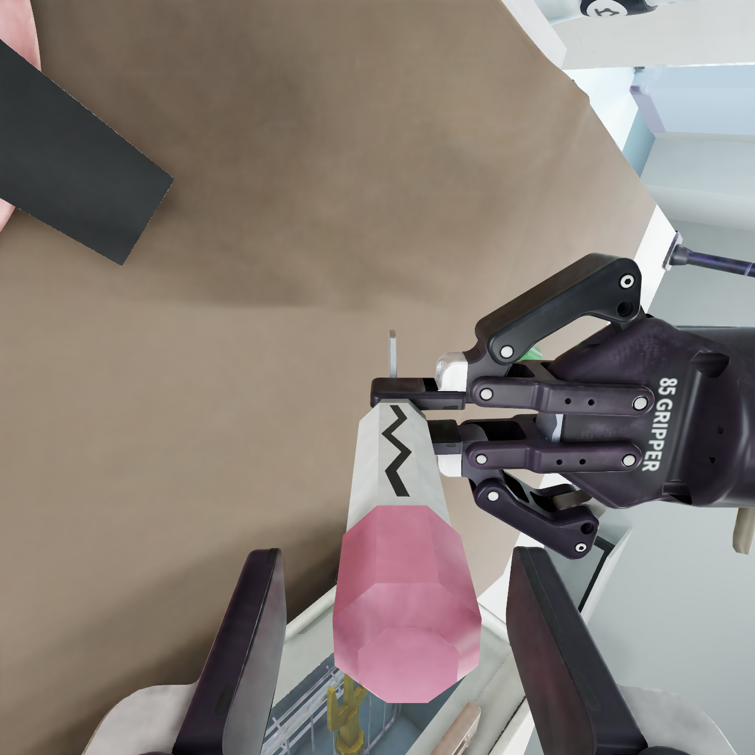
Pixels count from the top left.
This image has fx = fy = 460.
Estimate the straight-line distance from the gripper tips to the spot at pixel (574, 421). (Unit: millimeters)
approximately 115 mm
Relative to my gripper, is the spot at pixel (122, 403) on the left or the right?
left
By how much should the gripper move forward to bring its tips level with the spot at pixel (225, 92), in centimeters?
approximately 17.2 cm
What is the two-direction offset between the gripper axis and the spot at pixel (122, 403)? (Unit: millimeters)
left 137 mm and down 17 mm
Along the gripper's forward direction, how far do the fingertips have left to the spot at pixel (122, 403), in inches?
approximately 5.6 in
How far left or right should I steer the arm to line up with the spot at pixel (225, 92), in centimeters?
left 7.7 cm
